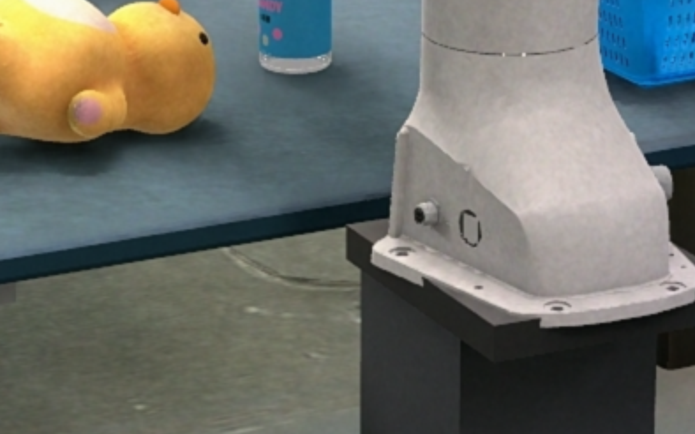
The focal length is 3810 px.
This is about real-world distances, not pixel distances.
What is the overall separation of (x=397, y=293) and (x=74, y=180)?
12.15 inches

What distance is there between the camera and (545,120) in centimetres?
232.8

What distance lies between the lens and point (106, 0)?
3.016m

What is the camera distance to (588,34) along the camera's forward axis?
235.3cm

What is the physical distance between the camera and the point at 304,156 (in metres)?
2.643

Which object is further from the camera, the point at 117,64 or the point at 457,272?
the point at 117,64

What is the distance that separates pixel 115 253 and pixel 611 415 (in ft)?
1.129

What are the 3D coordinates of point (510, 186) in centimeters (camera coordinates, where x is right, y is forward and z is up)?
(9.9, 230.7, 1.9)

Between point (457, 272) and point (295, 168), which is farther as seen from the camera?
point (295, 168)

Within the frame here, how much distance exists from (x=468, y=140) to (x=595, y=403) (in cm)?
19.7

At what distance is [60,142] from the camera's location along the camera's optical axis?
267.3 centimetres

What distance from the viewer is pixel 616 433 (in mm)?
2421

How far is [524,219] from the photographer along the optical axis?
7.525ft

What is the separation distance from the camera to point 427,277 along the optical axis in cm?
234.5

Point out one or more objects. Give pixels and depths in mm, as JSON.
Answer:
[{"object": "duck plush", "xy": [163, 73], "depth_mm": 2652}, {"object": "blue basket", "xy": [644, 32], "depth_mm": 2760}]

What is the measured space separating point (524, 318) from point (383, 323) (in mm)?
186

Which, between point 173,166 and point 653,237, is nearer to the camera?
point 653,237

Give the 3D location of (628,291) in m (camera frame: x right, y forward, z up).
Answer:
(0.170, 2.312, -0.045)
